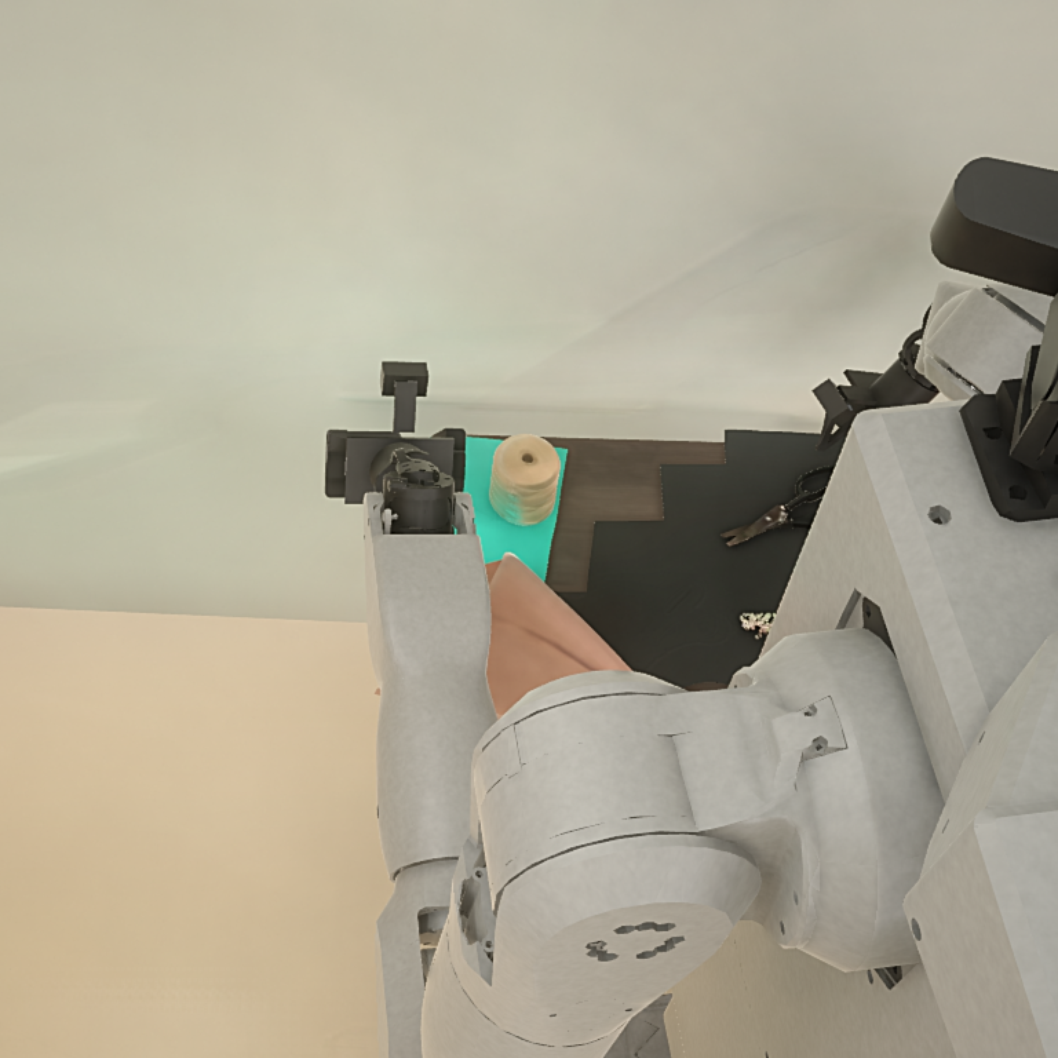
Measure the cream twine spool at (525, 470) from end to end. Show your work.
Real size ≈ 10.5 cm
Edge pixels: (517, 524), (531, 434)
Size in pixels = √((531 − 517)² + (524 − 434)²) = 91 px
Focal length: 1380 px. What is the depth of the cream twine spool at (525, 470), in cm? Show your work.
Distance from the camera = focal length × real size / size in pixels = 1380 × 10.5 / 91 = 159.2 cm
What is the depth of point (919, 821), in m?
0.57
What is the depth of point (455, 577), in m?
1.12
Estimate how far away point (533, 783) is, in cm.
60.4
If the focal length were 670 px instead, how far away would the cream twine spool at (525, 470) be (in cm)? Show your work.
Distance from the camera = focal length × real size / size in pixels = 670 × 10.5 / 91 = 77.3 cm
